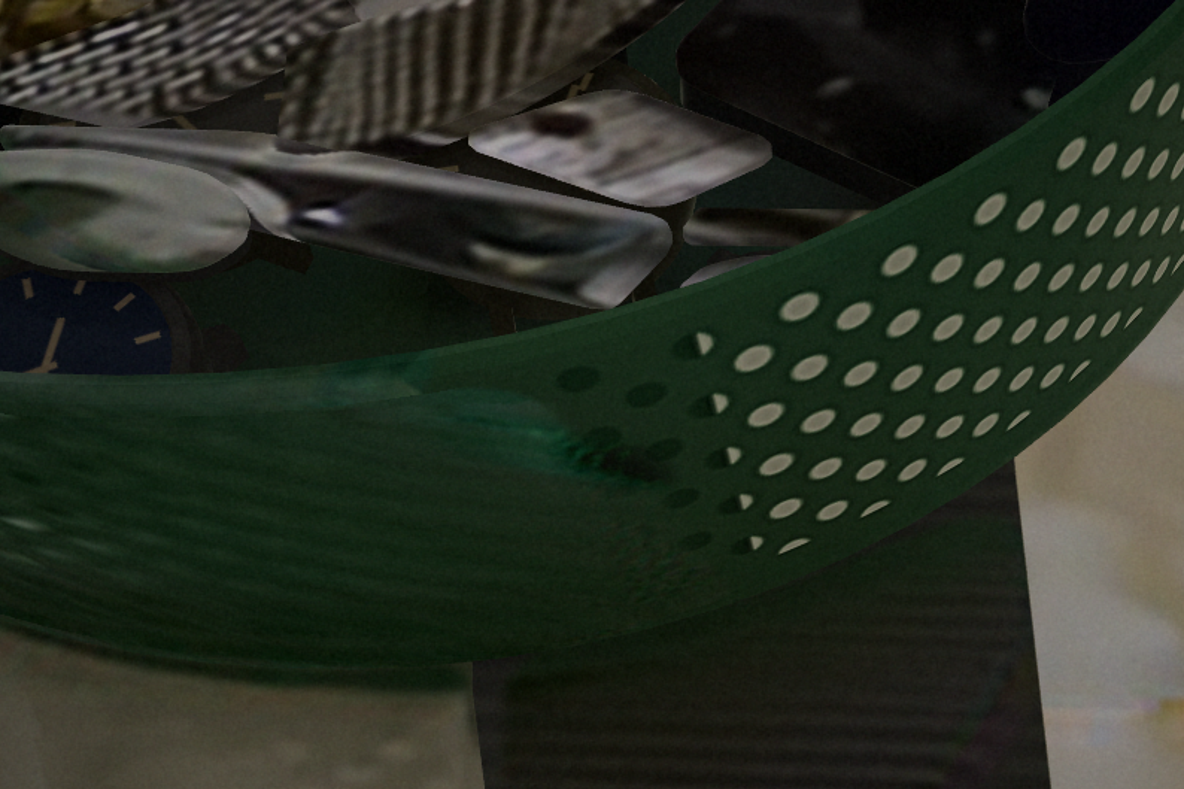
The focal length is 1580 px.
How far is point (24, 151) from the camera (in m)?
0.17
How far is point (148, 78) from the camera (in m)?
0.18
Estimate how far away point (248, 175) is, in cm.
17.5
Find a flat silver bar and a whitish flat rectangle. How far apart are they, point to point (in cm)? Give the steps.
Flat silver bar: pixel (518, 222), depth ≈ 17.2 cm
Whitish flat rectangle: pixel (643, 169), depth ≈ 17.7 cm
Gap across the image ≈ 1.5 cm
Depth gap = 17.7 - 17.2 = 0.5 cm
Total distance = sqrt(gap across the image^2 + depth gap^2) = sqrt(1.5^2 + 0.5^2) = 1.6 cm
